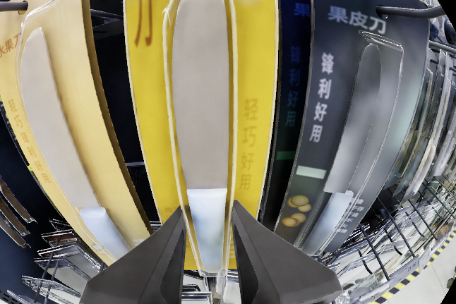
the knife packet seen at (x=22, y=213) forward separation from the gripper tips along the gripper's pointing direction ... 0.064 metres.
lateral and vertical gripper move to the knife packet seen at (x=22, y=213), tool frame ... 0.341 metres left; 0.115 metres down.
